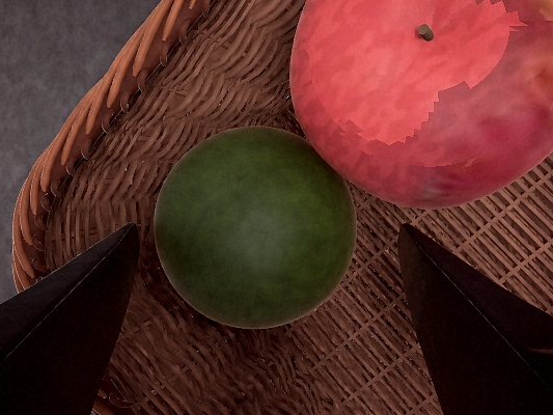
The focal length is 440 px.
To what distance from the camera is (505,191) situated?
15.2 cm

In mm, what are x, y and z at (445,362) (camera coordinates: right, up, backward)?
(39, -36, -102)

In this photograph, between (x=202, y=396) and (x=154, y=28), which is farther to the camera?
(x=202, y=396)

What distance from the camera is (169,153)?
0.520 ft

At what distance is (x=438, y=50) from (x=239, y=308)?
8.1 cm

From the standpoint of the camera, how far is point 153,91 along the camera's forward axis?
0.136 m

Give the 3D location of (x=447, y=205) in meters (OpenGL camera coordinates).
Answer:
(0.042, 0.000, -0.108)

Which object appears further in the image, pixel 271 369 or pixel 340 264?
pixel 271 369

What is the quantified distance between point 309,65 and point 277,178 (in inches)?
1.25

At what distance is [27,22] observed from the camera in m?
0.218

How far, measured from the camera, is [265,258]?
115 millimetres

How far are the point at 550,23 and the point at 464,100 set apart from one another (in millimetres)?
21

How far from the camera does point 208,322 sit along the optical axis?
167mm

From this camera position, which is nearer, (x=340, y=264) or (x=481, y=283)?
(x=481, y=283)

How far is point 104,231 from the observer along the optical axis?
0.156 metres

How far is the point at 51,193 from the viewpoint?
0.447 feet

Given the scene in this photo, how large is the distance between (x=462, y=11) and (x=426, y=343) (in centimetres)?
7.7
